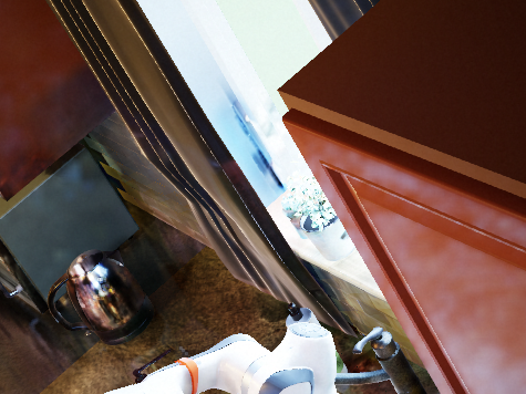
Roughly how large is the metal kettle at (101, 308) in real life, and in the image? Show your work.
True size ≈ 22.8 cm
Edges: (72, 262), (123, 343)
Size in the image = √((123 - 72)² + (343 - 262)²) = 96 px
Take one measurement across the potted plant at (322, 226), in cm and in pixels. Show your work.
True size ≈ 20.1 cm
Edges: (289, 176), (344, 258)
Size in the image = √((344 - 289)² + (258 - 176)²) = 99 px
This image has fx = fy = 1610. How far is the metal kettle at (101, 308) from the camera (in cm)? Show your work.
Depth = focal length × true size / size in the image = 1610 × 22.8 / 96 = 382.4 cm
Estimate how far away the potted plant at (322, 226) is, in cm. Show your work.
Depth = focal length × true size / size in the image = 1610 × 20.1 / 99 = 326.9 cm
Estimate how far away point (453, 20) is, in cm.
167.1
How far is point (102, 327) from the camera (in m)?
3.789
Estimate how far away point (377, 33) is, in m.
1.724
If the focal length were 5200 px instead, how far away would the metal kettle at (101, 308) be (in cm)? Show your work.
Depth = focal length × true size / size in the image = 5200 × 22.8 / 96 = 1235.0 cm
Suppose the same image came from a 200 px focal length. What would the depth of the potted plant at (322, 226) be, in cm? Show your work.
Depth = focal length × true size / size in the image = 200 × 20.1 / 99 = 40.6 cm
